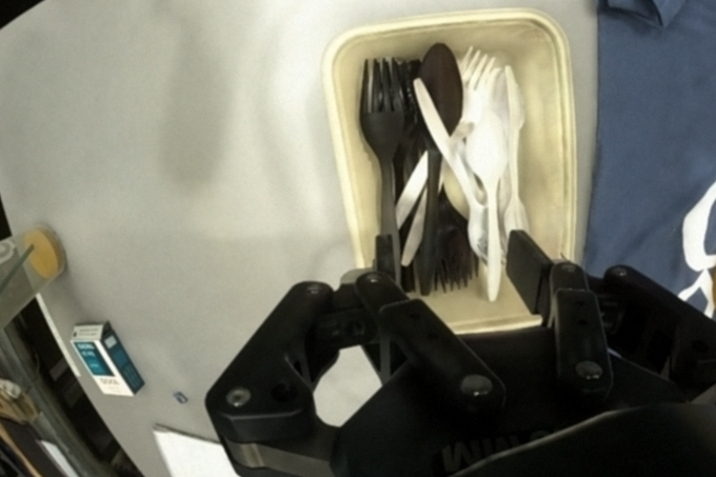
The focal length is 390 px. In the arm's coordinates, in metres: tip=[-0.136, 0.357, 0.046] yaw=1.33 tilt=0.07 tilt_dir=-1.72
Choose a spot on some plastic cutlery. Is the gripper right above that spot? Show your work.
Plastic cutlery: pixel (413, 116)
Where the gripper would land: (435, 189)
Offset right in the picture ≈ -0.014 m
Offset up in the picture ≈ 0.048 m
Picture right, in the arm's axes = (cos(yaw), sin(yaw)) = (cos(1.33), sin(1.33)) = (0.238, 0.971)
Picture up, in the arm's axes = (-sin(yaw), cos(yaw)) = (-0.971, 0.238)
Move = offset right × picture right + offset up × picture up = -0.014 × (0.238, 0.971) + 0.048 × (-0.971, 0.238) = (-0.050, -0.002) m
New position = tip + move = (-0.136, 0.357) + (-0.050, -0.002) = (-0.186, 0.355) m
Length of the move = √((-0.050)² + (-0.002)²) = 0.050 m
Lined up (within 0.02 m)? 0.050 ≥ 0.02, so no
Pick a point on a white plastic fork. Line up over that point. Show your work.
White plastic fork: pixel (470, 94)
Where the gripper would land: (435, 189)
Offset right in the picture ≈ 0.025 m
Offset up in the picture ≈ 0.063 m
Picture right, in the arm's axes = (cos(yaw), sin(yaw)) = (cos(1.33), sin(1.33)) = (0.238, 0.971)
Picture up, in the arm's axes = (-sin(yaw), cos(yaw)) = (-0.971, 0.238)
Move = offset right × picture right + offset up × picture up = 0.025 × (0.238, 0.971) + 0.063 × (-0.971, 0.238) = (-0.055, 0.039) m
New position = tip + move = (-0.136, 0.357) + (-0.055, 0.039) = (-0.191, 0.396) m
Length of the move = √((-0.055)² + 0.039²) = 0.067 m
Lined up before the move (within 0.02 m)? 0.067 ≥ 0.02, so no
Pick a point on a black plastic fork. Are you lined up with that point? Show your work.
Black plastic fork: pixel (454, 237)
Where the gripper would land: (435, 189)
Offset right in the picture ≈ 0.015 m
Offset up in the picture ≈ -0.037 m
Picture right, in the arm's axes = (cos(yaw), sin(yaw)) = (cos(1.33), sin(1.33)) = (0.238, 0.971)
Picture up, in the arm's axes = (-sin(yaw), cos(yaw)) = (-0.971, 0.238)
Move = offset right × picture right + offset up × picture up = 0.015 × (0.238, 0.971) + (-0.037) × (-0.971, 0.238) = (0.039, 0.006) m
New position = tip + move = (-0.136, 0.357) + (0.039, 0.006) = (-0.097, 0.363) m
Length of the move = √(0.039² + 0.006²) = 0.039 m
Lined up (within 0.02 m)? 0.039 ≥ 0.02, so no
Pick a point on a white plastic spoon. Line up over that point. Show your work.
White plastic spoon: pixel (488, 143)
Where the gripper would land: (435, 189)
Offset right in the picture ≈ 0.037 m
Offset up in the picture ≈ 0.029 m
Picture right, in the arm's axes = (cos(yaw), sin(yaw)) = (cos(1.33), sin(1.33)) = (0.238, 0.971)
Picture up, in the arm's axes = (-sin(yaw), cos(yaw)) = (-0.971, 0.238)
Move = offset right × picture right + offset up × picture up = 0.037 × (0.238, 0.971) + 0.029 × (-0.971, 0.238) = (-0.019, 0.043) m
New position = tip + move = (-0.136, 0.357) + (-0.019, 0.043) = (-0.155, 0.400) m
Length of the move = √((-0.019)² + 0.043²) = 0.047 m
Lined up before the move (within 0.02 m)? 0.047 ≥ 0.02, so no
